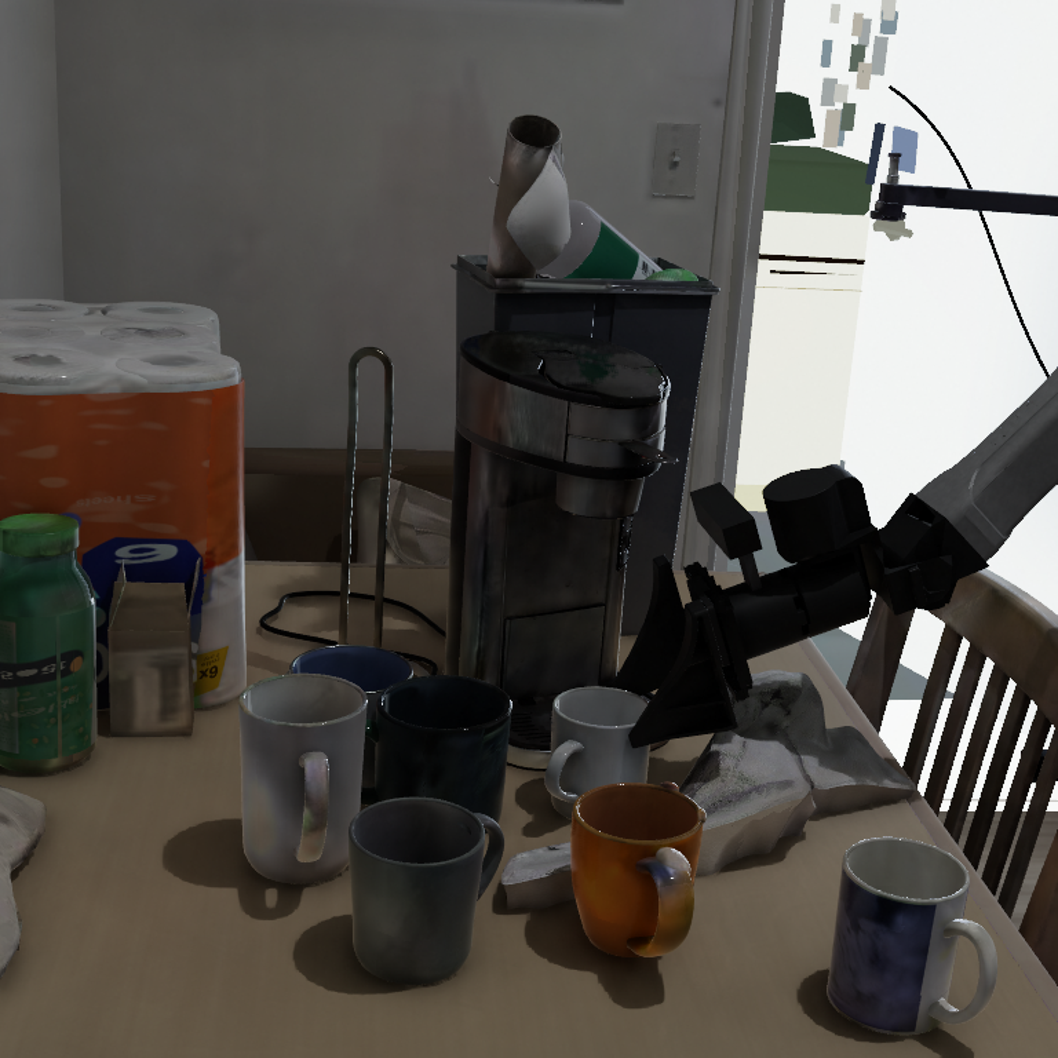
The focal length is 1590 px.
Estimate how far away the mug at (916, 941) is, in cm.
98.2
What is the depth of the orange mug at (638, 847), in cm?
109.0
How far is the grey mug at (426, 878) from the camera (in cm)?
102.6
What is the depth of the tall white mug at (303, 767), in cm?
112.1
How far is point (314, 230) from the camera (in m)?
2.374
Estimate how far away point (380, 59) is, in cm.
230.7
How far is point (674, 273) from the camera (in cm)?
147.6
